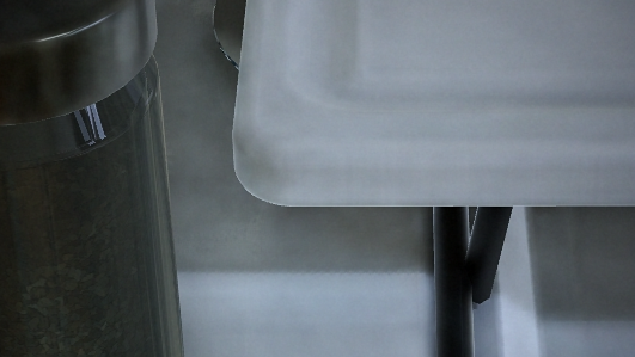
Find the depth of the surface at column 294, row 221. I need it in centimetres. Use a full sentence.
The distance from the camera to the surface at column 294, row 221 is 40.3 centimeters.
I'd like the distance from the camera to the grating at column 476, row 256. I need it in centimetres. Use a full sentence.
From where the picture was taken, the grating at column 476, row 256 is about 38.5 centimeters away.
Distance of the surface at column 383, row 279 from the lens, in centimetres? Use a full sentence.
The distance from the camera to the surface at column 383, row 279 is 38.8 centimeters.
